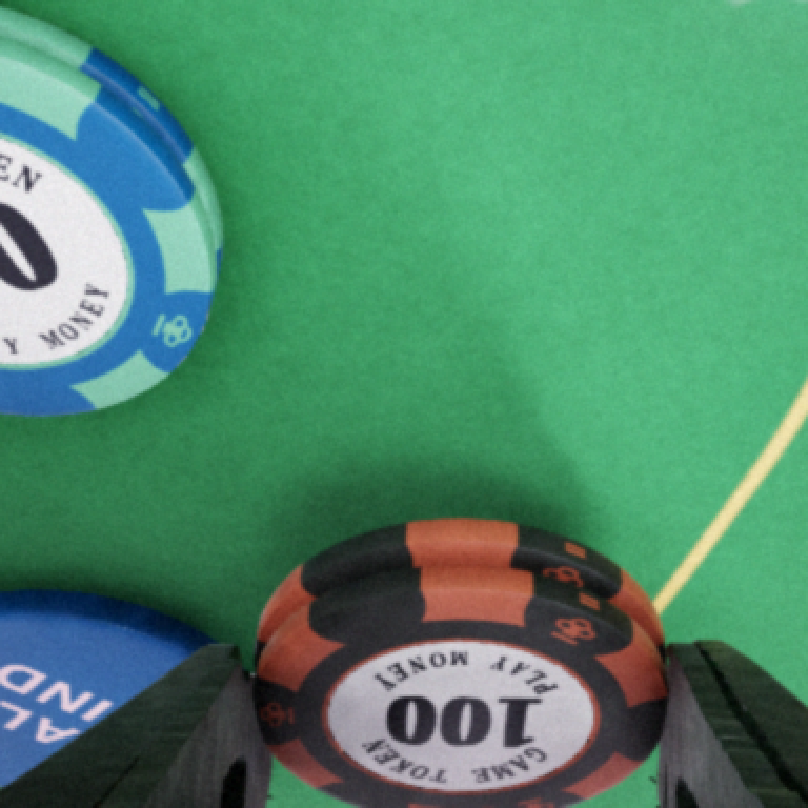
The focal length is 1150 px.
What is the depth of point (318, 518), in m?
0.132
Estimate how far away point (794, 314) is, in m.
0.111
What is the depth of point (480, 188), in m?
0.101
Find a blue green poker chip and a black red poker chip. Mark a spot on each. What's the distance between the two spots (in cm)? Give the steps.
Blue green poker chip: at (177, 142), depth ≈ 9.5 cm
Black red poker chip: at (474, 689), depth ≈ 10.6 cm
Gap in the image plane ≈ 5.4 cm
Depth gap = 10.6 - 9.5 = 1.1 cm
Total distance = √(gap in the image plane² + depth gap²) = √(5.4² + 1.1²) = 5.5 cm
